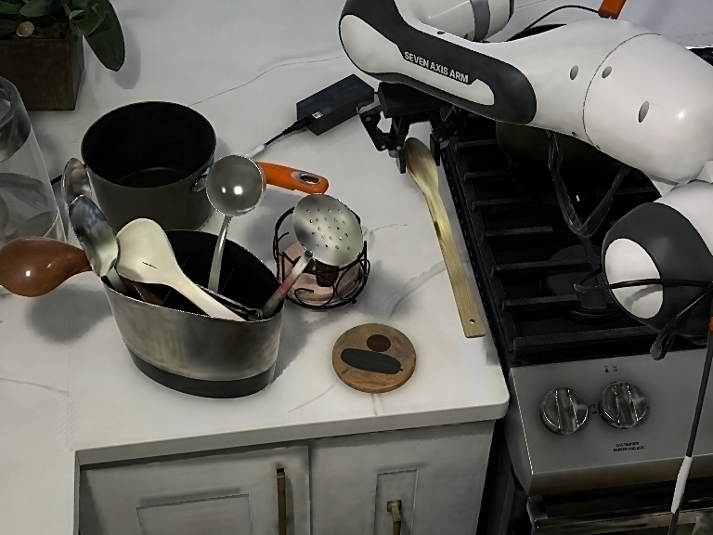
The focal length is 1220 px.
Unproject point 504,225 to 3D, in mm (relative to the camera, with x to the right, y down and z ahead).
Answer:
(200, -57, 1644)

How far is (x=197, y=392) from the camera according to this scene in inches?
55.25

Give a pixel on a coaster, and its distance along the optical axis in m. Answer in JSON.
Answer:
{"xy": [378, 364], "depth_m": 1.436}

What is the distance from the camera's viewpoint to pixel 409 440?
1476mm

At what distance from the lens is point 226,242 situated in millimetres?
1366

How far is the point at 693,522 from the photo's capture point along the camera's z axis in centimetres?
149.0

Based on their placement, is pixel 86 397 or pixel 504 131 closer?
pixel 86 397

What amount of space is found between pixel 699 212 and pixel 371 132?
54.2cm

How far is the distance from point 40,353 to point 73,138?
39.2cm

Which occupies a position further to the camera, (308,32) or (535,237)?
(308,32)

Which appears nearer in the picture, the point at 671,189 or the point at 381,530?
the point at 671,189

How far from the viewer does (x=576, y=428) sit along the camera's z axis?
138.7cm

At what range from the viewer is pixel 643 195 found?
1.62m

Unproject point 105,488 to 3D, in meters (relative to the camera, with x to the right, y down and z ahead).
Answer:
(-0.297, 0.261, 1.440)

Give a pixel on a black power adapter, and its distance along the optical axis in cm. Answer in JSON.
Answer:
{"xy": [334, 107], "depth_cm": 172.9}

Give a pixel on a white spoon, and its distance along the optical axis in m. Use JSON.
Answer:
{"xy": [144, 241], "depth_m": 1.364}

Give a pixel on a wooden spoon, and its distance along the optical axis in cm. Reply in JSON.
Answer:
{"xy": [416, 159], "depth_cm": 148.0}

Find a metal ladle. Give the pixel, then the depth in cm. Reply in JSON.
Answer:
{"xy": [238, 184], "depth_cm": 139.4}

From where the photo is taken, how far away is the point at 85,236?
1.30m

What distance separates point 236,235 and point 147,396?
0.912 ft

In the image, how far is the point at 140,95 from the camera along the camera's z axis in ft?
5.88

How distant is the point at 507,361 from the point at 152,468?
1.434ft
